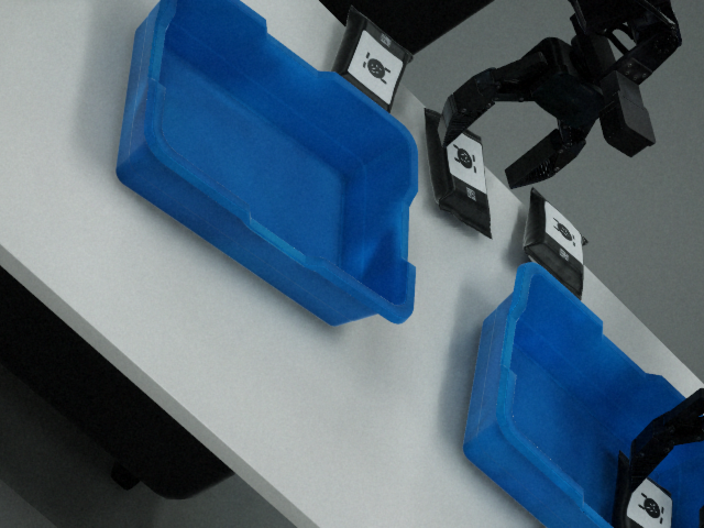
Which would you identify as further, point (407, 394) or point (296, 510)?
point (407, 394)

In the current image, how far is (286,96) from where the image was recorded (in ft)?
7.874

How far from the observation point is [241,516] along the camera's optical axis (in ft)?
10.947

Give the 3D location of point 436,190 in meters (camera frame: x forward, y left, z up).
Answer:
(2.562, -0.084, 0.073)

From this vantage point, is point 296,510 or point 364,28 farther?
point 364,28

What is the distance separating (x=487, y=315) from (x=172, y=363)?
490 millimetres

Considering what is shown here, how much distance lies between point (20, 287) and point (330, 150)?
2.128ft

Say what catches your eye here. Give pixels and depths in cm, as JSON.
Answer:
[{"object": "black packet", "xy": [471, 199], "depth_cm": 257.4}, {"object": "blue bin", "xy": [245, 118], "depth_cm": 239.5}]

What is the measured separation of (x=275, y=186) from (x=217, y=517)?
1.006 meters

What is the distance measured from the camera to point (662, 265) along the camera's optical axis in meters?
4.491

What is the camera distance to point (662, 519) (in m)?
2.552

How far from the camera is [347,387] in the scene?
232.3 cm

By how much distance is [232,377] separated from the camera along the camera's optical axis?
220.7 cm

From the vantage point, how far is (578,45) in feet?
8.250

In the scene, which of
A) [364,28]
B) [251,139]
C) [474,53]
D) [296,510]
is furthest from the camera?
[474,53]

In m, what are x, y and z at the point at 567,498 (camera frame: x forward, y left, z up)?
(2.403, -0.200, -0.219)

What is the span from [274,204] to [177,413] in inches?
11.51

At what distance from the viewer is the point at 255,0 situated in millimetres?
2504
